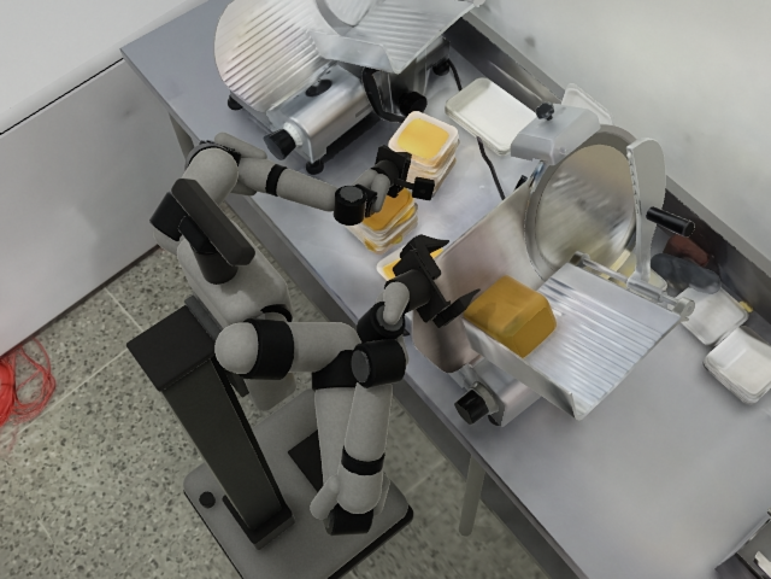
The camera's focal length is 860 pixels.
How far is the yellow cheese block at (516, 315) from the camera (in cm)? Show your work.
Physical size: about 13.9 cm
Opposite edges: (484, 292), (547, 337)
Size in the image = sqrt((547 - 484)^2 + (337 - 292)^2) = 77 px
Depth = focal length * physical size / size in the image = 860 * 13.9 / 77 = 155.2 cm
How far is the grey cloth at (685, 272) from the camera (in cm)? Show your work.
Physical size: about 6.3 cm
Opposite edges: (679, 289), (690, 262)
Size in the image = sqrt((690 - 679)^2 + (289 - 262)^2) = 29 px
Depth = focal length * physical size / size in the image = 860 * 6.3 / 29 = 186.8 cm
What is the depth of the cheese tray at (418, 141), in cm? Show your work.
Physical size: about 12.4 cm
Opposite edges: (400, 125), (446, 150)
Size in the image = sqrt((446 - 400)^2 + (150 - 125)^2) = 52 px
Depth = focal length * physical size / size in the image = 860 * 12.4 / 52 = 205.1 cm
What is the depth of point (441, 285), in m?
1.521
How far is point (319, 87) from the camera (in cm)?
199.6
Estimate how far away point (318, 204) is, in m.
1.723
